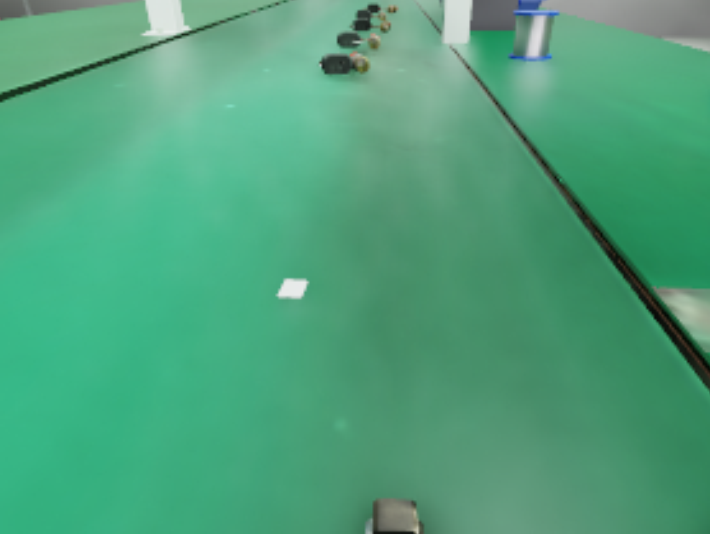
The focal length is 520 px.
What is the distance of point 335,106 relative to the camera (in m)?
0.455

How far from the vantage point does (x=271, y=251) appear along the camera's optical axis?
0.710 feet

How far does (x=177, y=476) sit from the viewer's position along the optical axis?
0.115 metres

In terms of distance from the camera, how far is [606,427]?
0.126 m

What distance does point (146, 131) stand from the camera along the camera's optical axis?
379 millimetres

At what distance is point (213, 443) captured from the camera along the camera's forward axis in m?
0.124

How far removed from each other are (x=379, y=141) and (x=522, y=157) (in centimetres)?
9.4

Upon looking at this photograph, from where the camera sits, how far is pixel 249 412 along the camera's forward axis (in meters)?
0.133

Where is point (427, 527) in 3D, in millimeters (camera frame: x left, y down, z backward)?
(-16, 56, -102)

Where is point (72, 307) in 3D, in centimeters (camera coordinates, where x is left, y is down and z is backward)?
(9.4, 1.6, -17.9)

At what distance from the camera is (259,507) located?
10.7cm

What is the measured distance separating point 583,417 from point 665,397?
2.7 cm

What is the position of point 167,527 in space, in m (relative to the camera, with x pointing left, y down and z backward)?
(0.039, 0.055, -0.103)

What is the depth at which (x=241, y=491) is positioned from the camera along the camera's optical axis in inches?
4.37
